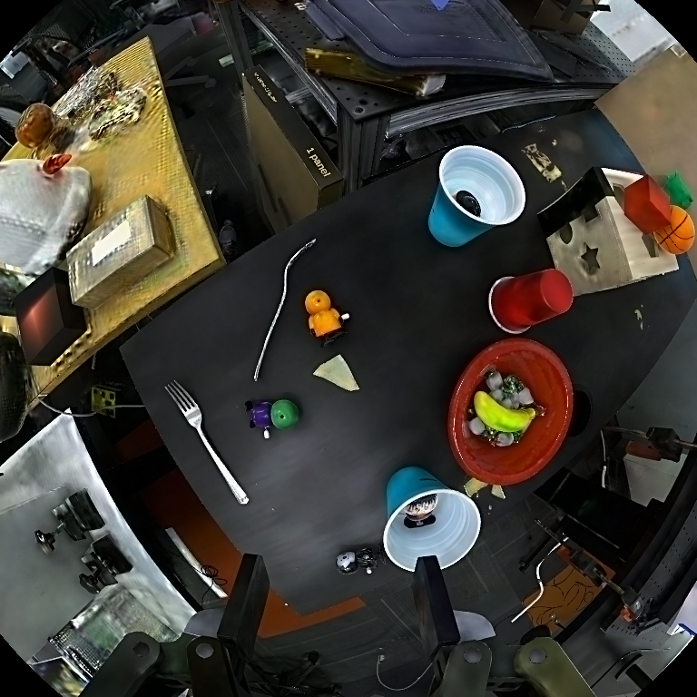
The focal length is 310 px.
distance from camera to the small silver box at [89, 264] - 30 cm.
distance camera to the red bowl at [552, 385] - 34 cm.
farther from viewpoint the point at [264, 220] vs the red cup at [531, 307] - The point at [264, 220].
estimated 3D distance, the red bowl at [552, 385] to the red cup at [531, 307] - 12 cm.
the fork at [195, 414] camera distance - 36 cm.
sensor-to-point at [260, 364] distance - 37 cm.
